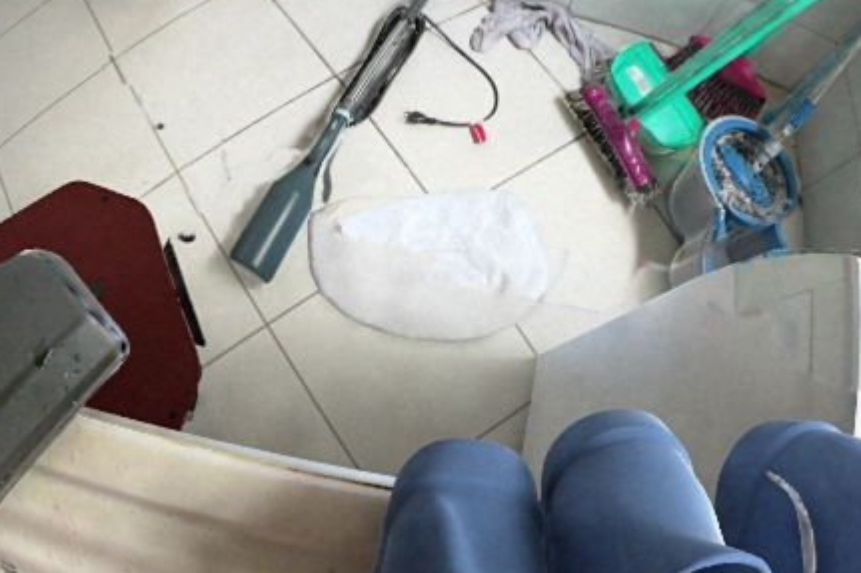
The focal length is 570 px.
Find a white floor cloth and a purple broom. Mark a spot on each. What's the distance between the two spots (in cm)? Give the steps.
White floor cloth: at (376, 260), depth ~ 109.7 cm
Purple broom: at (618, 154), depth ~ 108.9 cm
Gap across the image ~ 56.3 cm
Depth gap = 109.7 - 108.9 = 0.8 cm
Straight-line distance = sqrt(gap across the image**2 + depth gap**2) = sqrt(56.3**2 + 0.8**2) = 56.3 cm
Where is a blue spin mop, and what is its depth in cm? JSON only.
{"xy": [758, 172], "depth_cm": 97.1}
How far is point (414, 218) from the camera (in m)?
1.126
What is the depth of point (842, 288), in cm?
26.2
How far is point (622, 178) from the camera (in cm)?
113.0
